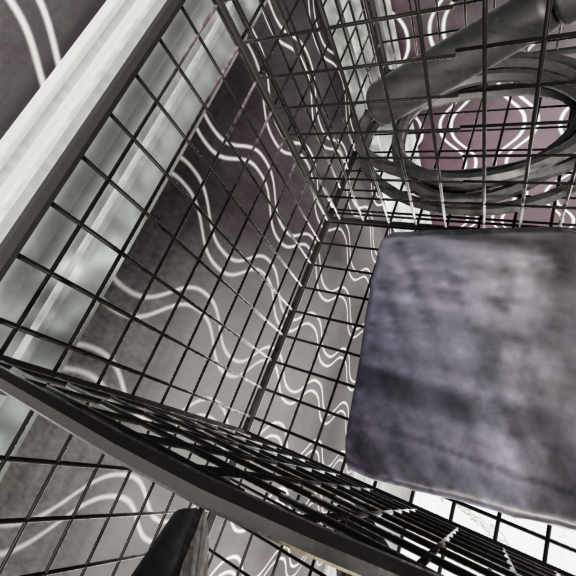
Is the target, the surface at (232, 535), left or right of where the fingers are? left
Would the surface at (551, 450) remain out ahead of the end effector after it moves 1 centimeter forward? Yes.
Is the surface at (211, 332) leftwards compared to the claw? Yes.
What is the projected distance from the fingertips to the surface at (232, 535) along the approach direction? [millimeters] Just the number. 104
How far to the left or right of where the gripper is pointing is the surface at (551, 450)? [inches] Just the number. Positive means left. -3
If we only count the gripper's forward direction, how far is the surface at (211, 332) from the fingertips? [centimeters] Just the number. 11
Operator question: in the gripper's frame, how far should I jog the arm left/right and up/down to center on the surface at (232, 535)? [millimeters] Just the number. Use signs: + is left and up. [27, -143]
